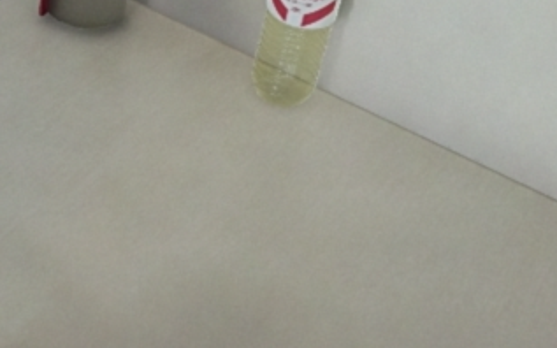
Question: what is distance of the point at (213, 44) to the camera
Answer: approximately 1.022 m

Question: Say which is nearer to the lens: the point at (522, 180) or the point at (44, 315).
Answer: the point at (44, 315)

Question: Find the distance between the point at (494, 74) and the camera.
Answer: approximately 0.916 m

